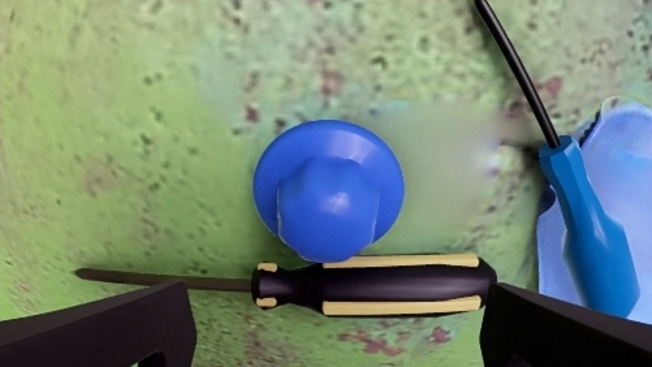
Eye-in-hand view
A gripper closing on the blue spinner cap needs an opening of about 5 cm.
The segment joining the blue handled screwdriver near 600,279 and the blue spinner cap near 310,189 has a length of 12 cm.
